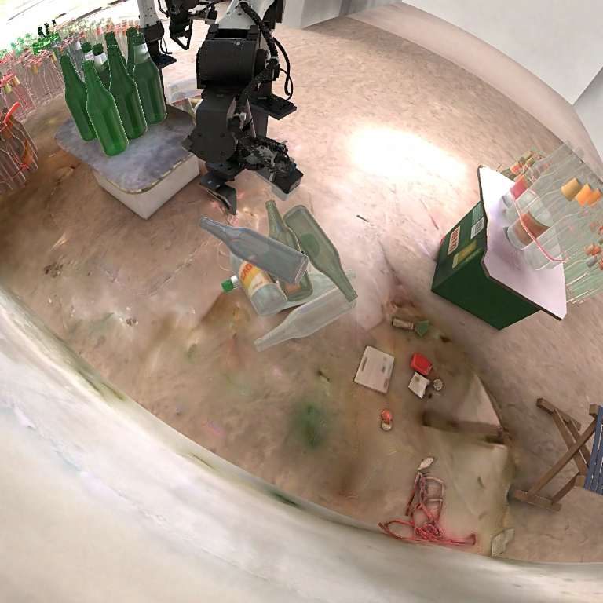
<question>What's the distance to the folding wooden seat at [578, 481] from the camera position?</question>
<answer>0.467 meters</answer>
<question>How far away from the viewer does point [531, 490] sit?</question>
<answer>0.653 meters</answer>
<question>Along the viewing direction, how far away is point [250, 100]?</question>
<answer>0.724 meters</answer>
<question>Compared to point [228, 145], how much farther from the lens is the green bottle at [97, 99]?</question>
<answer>0.142 meters</answer>
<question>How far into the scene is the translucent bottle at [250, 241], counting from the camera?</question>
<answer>0.626 meters</answer>
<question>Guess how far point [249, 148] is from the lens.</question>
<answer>0.278 meters</answer>
